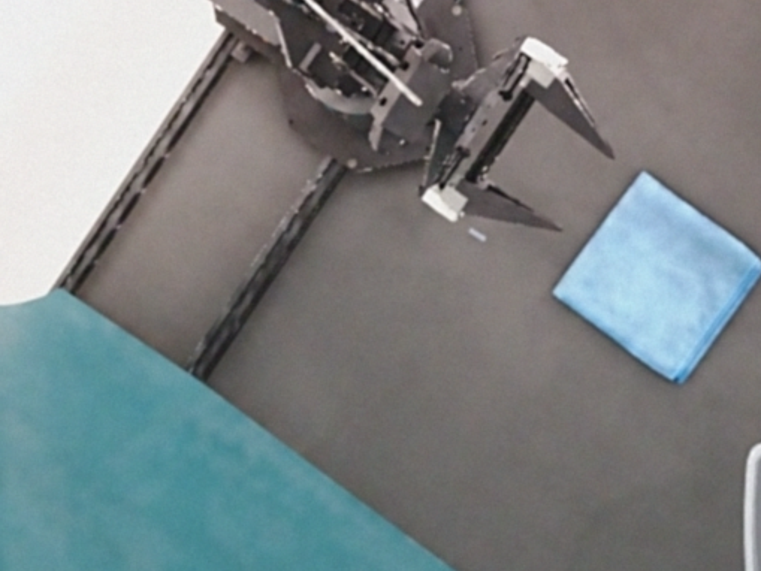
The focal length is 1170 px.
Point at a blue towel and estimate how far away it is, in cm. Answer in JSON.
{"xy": [678, 259], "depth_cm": 118.4}
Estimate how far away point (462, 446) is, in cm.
120.4
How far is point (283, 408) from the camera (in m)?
1.228
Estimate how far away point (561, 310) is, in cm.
120.2
